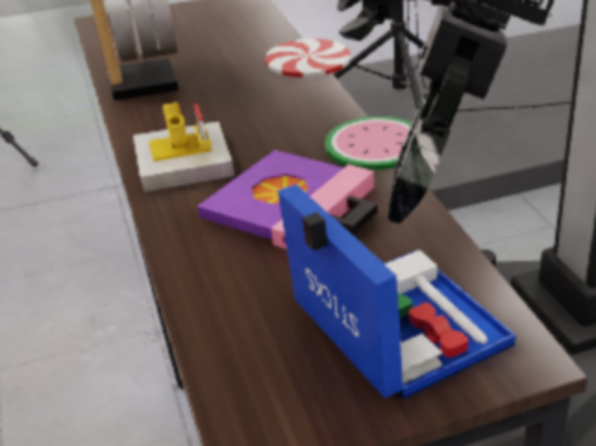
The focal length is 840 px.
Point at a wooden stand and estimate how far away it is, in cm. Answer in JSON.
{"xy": [165, 80], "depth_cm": 121.9}
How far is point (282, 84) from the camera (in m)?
1.237
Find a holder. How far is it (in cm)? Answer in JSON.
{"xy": [163, 150], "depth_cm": 103.3}
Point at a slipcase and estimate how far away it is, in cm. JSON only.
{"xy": [235, 204], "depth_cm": 95.7}
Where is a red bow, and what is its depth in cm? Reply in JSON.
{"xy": [434, 324], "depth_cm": 77.3}
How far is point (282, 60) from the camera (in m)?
1.287
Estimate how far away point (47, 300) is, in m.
2.308
